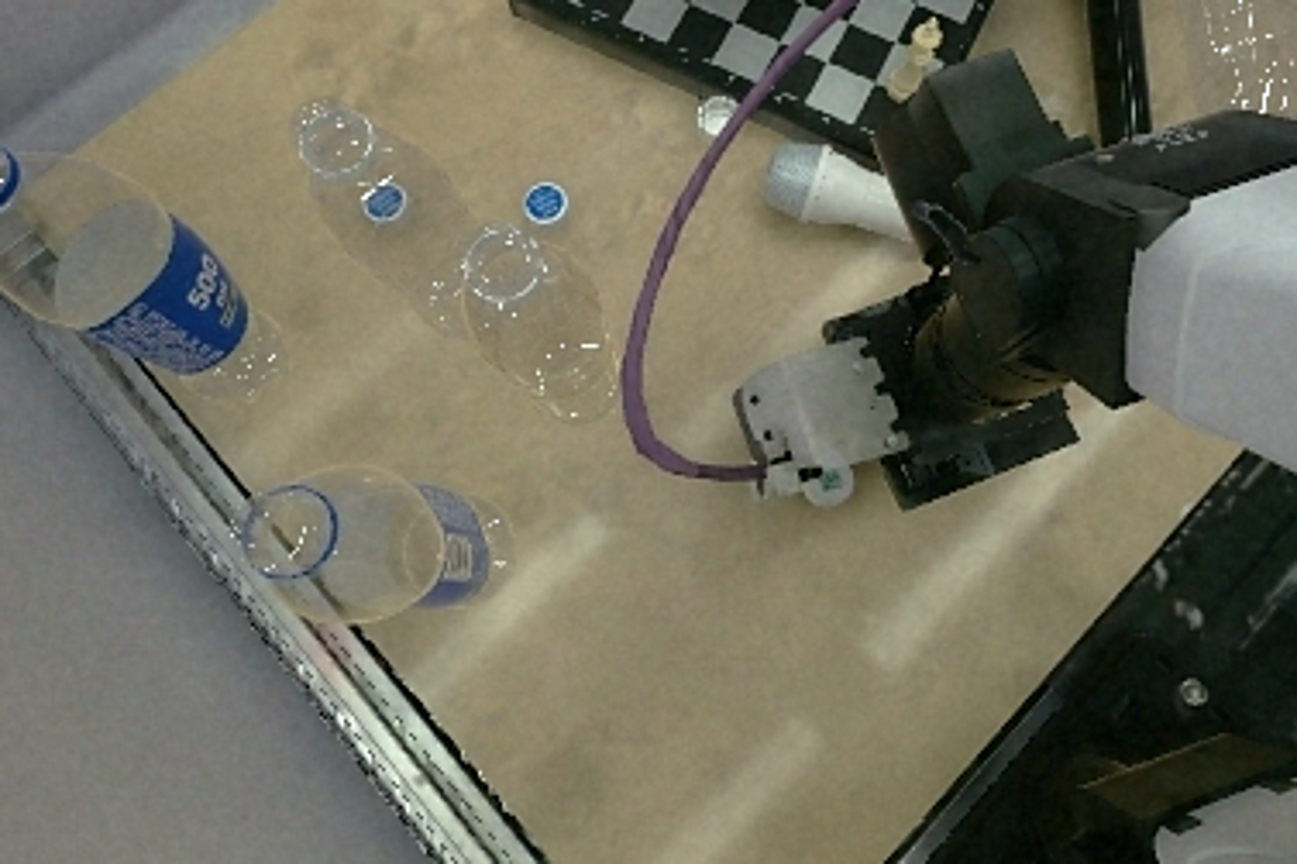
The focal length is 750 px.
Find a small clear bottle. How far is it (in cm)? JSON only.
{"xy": [373, 218], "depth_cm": 33.3}
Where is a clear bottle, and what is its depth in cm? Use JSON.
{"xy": [94, 270], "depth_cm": 32.3}
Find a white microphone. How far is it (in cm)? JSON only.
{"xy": [803, 184], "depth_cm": 47.0}
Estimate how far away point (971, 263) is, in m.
0.226
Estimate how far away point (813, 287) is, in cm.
50.0
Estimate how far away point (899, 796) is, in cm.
42.4
